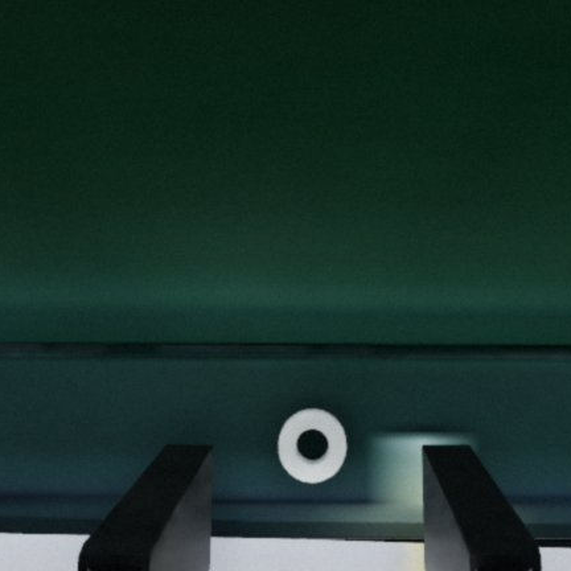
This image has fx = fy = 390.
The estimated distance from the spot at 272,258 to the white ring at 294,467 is 4.3 centimetres.
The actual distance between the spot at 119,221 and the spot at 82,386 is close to 3.6 centimetres.
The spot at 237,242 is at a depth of 9.7 centimetres.
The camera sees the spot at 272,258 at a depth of 9.7 centimetres.
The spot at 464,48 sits 8.1 centimetres from the camera.
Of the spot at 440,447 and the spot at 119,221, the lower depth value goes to the spot at 440,447.
